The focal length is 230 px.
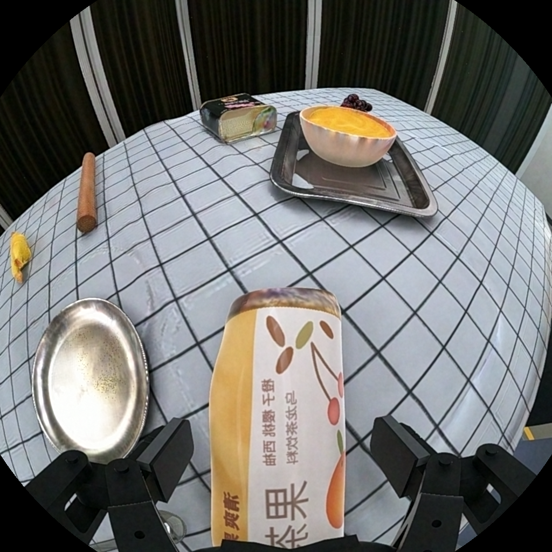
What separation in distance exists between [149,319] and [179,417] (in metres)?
0.074

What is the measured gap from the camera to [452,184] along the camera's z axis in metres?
0.253

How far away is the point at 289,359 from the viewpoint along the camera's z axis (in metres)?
0.076

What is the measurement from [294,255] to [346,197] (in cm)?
7.4

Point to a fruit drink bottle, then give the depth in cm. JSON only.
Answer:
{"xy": [296, 429], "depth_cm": 6.5}

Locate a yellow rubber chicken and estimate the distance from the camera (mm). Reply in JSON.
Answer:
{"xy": [20, 253], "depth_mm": 157}

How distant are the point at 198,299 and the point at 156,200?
0.451 feet

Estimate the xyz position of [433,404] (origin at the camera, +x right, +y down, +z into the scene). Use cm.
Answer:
(11.0, 9.0, 11.4)

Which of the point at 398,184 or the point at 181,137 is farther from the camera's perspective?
the point at 181,137

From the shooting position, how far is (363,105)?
31.4cm

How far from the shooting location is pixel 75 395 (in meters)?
0.109

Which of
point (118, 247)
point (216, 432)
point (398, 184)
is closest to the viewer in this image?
point (216, 432)

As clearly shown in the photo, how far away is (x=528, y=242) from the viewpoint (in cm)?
20.4

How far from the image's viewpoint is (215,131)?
0.919 ft

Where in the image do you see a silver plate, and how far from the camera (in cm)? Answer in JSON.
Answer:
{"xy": [72, 364], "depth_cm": 12.2}

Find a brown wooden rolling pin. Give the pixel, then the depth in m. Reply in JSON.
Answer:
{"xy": [84, 202], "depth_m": 0.190}

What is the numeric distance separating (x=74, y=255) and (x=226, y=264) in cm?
18.7

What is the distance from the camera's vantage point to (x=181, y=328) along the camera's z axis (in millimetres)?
145

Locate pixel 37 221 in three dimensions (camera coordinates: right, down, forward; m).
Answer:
(-0.406, -0.093, 0.223)

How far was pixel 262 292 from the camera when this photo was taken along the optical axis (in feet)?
0.306

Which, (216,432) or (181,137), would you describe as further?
(181,137)
